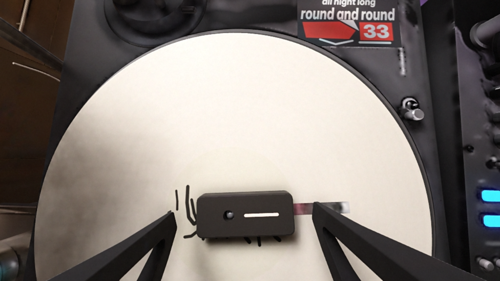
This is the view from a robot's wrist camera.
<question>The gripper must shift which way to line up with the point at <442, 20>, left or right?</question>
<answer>Right</answer>
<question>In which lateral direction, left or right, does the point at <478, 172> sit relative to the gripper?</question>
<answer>Right</answer>
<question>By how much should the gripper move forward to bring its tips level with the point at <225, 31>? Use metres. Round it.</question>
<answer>About 0.09 metres</answer>
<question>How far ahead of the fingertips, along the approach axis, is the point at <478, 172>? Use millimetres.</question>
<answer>About 22 millimetres</answer>
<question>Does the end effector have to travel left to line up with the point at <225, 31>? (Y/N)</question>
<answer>Y</answer>
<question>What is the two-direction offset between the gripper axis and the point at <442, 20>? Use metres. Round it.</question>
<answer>Right by 0.17 metres, up by 0.13 metres</answer>
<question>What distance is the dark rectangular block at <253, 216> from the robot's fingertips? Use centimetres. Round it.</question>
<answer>About 1 centimetre</answer>
